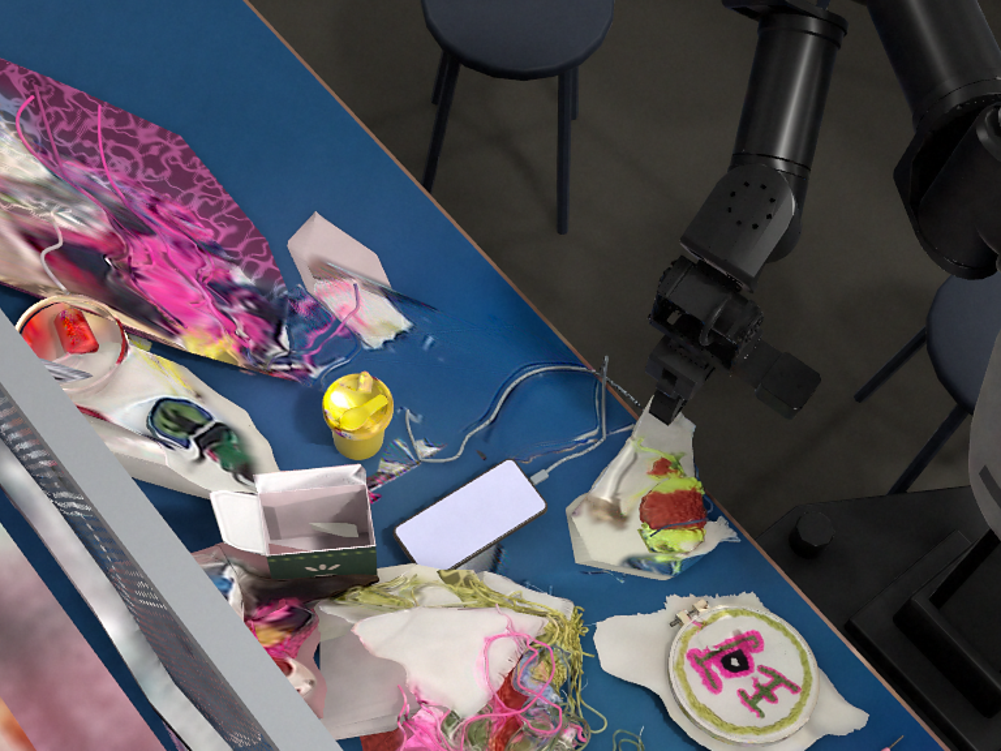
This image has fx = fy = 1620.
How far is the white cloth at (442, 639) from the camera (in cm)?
165.5
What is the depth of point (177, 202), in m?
1.922
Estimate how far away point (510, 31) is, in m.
2.438
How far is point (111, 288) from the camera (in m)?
1.814
